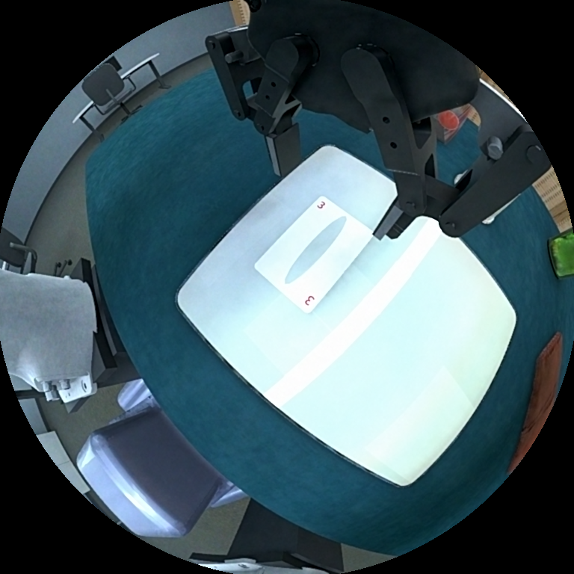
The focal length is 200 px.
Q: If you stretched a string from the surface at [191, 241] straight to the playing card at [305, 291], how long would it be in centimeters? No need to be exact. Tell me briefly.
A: distance from the surface at [191, 241] to the playing card at [305, 291] is roughly 12 cm
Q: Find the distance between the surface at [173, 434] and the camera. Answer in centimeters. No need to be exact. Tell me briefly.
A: The estimated depth of the surface at [173, 434] from the camera is 25 cm.
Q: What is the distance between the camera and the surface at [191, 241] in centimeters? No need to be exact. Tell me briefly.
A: The surface at [191, 241] lies at roughly 18 cm from the camera.
